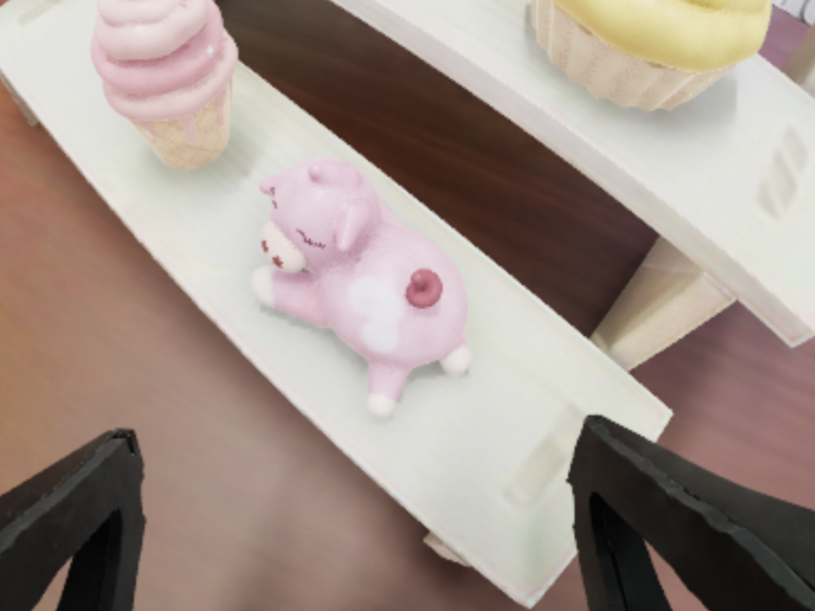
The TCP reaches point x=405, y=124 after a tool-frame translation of 2.4 cm to the right, 1.5 cm up and 17.2 cm forward.
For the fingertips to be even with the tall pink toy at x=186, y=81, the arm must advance 7.0 cm.
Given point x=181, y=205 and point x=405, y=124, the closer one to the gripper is point x=181, y=205.
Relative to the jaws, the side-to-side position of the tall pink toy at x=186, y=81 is 4.0 cm to the left.
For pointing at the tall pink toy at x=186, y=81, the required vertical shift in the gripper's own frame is up.
